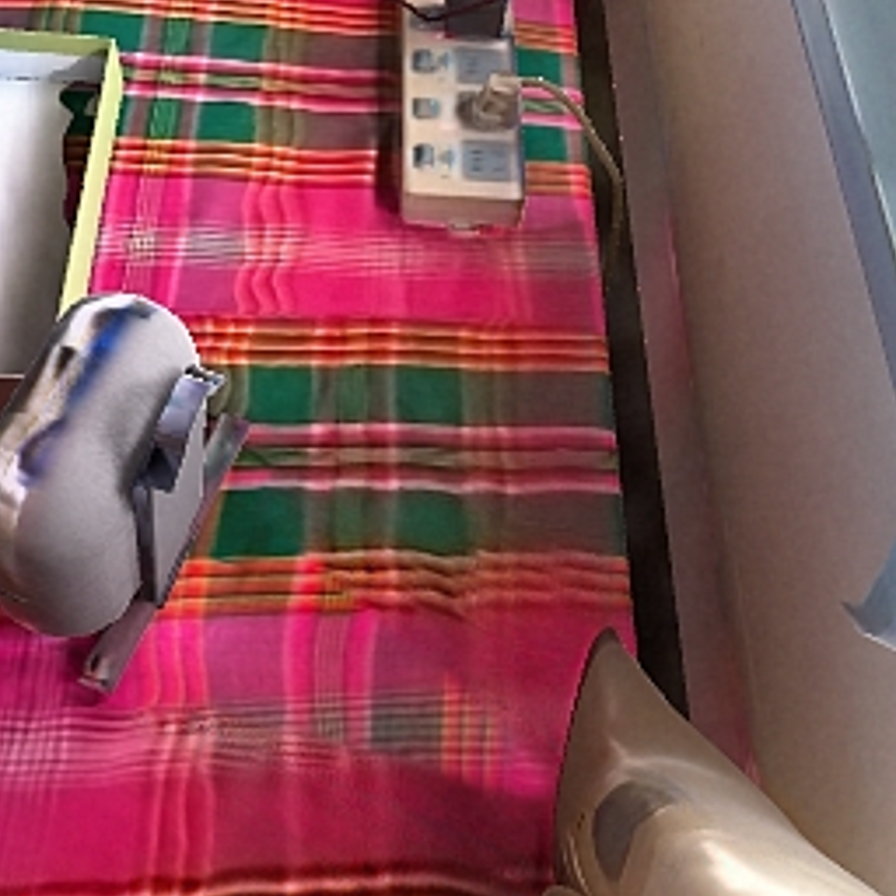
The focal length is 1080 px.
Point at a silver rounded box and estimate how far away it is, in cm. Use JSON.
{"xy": [96, 414], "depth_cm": 41.2}
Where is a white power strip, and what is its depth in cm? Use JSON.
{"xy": [439, 176], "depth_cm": 65.2}
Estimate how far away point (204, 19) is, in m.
0.734
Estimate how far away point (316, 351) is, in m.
0.608
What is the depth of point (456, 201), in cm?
64.9
